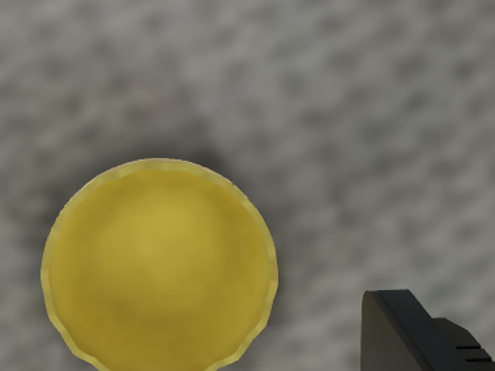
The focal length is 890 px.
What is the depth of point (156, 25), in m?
0.188
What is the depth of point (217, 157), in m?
0.194
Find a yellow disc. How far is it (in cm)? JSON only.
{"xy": [157, 230], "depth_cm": 19.2}
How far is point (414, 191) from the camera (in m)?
0.196
